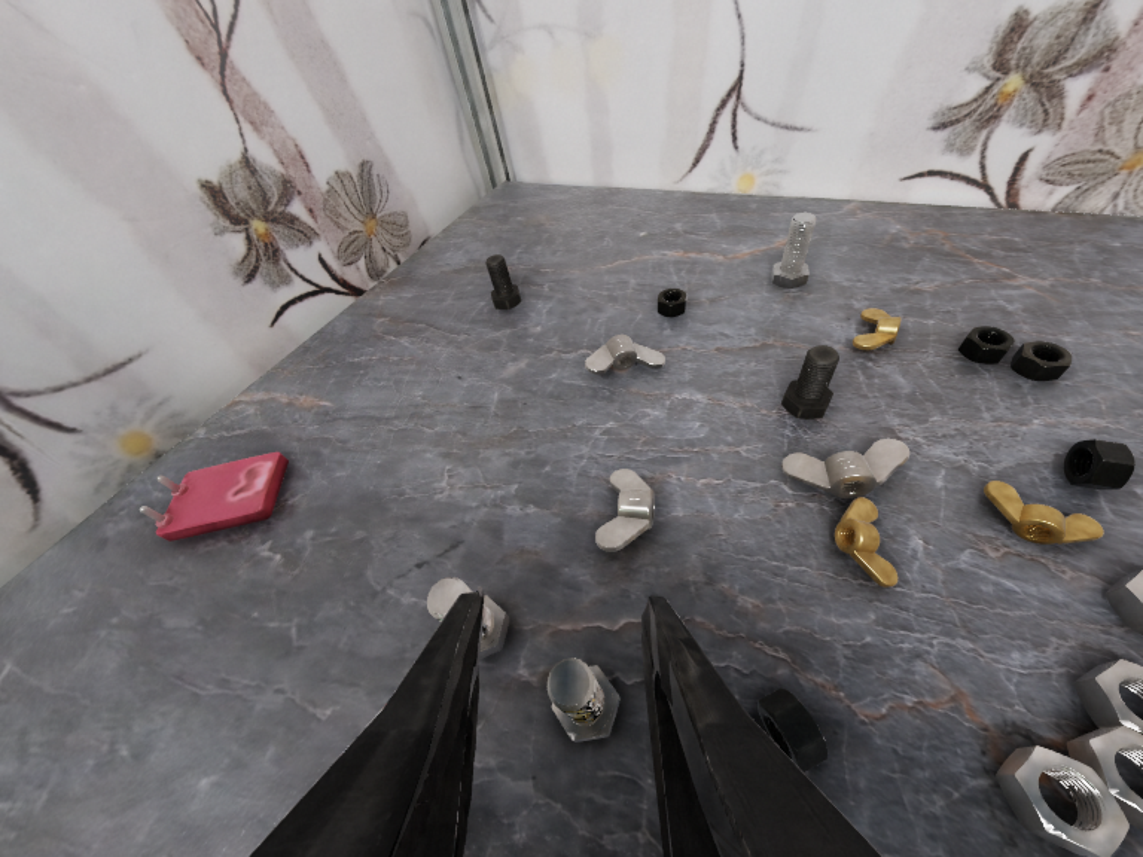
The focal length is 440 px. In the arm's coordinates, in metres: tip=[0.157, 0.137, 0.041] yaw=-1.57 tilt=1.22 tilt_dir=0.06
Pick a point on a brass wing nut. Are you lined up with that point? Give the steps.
Brass wing nut: at (1032, 525)
Going straight down, the gripper lands at: (605, 691)
Offset right in the image ≈ 0.195 m
Offset up in the image ≈ 0.058 m
Image right, in the arm's axes = (cos(yaw), sin(yaw)) = (cos(-1.57), sin(-1.57)) = (0.001, -1.000)
Image up, in the arm's axes = (-sin(yaw), cos(yaw)) = (1.000, 0.001)
Move = offset right × image right + offset up × image up = 0.195 × (0.001, -1.000) + 0.058 × (1.000, 0.001) = (0.058, -0.195) m
Goal = tip + move = (0.157, 0.137) + (0.058, -0.195) = (0.215, -0.058) m
Length of the move = √(0.058² + (-0.195)²) = 0.203 m
Lined up (within 0.02 m)? 0.203 ≥ 0.02, so no
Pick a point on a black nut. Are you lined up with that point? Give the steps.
Black nut: at (1085, 459)
Going straight down, the gripper lands at: (605, 691)
Offset right in the image ≈ 0.235 m
Offset up in the image ≈ 0.088 m
Image right, in the arm's axes = (cos(yaw), sin(yaw)) = (cos(-1.57), sin(-1.57)) = (0.001, -1.000)
Image up, in the arm's axes = (-sin(yaw), cos(yaw)) = (1.000, 0.001)
Move = offset right × image right + offset up × image up = 0.235 × (0.001, -1.000) + 0.088 × (1.000, 0.001) = (0.088, -0.235) m
Goal = tip + move = (0.157, 0.137) + (0.088, -0.235) = (0.245, -0.098) m
Length of the move = √(0.088² + (-0.235)²) = 0.251 m
Lined up (within 0.02 m)? 0.251 ≥ 0.02, so no
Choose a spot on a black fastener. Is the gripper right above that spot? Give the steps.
Black fastener: at (985, 348)
Going straight down, the gripper lands at: (605, 691)
Offset right in the image ≈ 0.232 m
Offset up in the image ≈ 0.163 m
Image right, in the arm's axes = (cos(yaw), sin(yaw)) = (cos(-1.57), sin(-1.57)) = (0.001, -1.000)
Image up, in the arm's axes = (-sin(yaw), cos(yaw)) = (1.000, 0.001)
Move = offset right × image right + offset up × image up = 0.232 × (0.001, -1.000) + 0.163 × (1.000, 0.001) = (0.163, -0.232) m
Goal = tip + move = (0.157, 0.137) + (0.163, -0.232) = (0.320, -0.095) m
Length of the move = √(0.163² + (-0.232)²) = 0.284 m
Lined up (within 0.02 m)? 0.284 ≥ 0.02, so no
